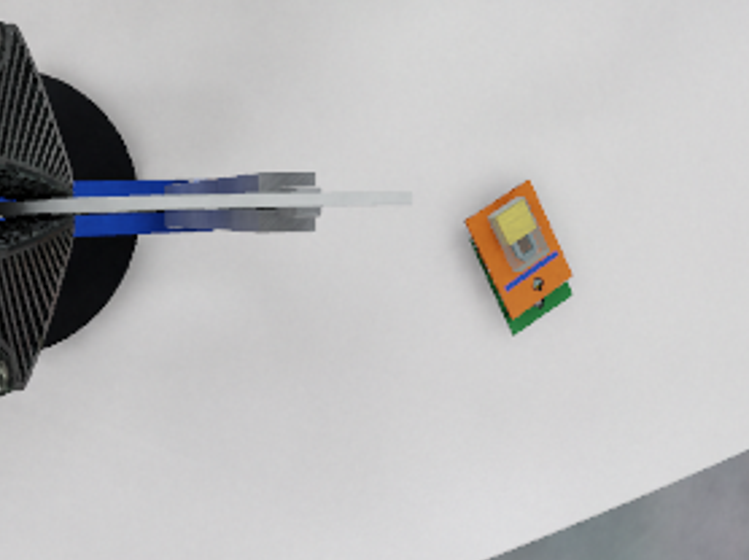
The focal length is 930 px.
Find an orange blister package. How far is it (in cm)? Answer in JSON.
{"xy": [499, 238], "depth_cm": 57.3}
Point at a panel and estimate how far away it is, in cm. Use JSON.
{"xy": [305, 197], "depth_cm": 19.9}
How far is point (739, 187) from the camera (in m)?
0.702
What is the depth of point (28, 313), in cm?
15.7
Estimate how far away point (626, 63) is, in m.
0.632
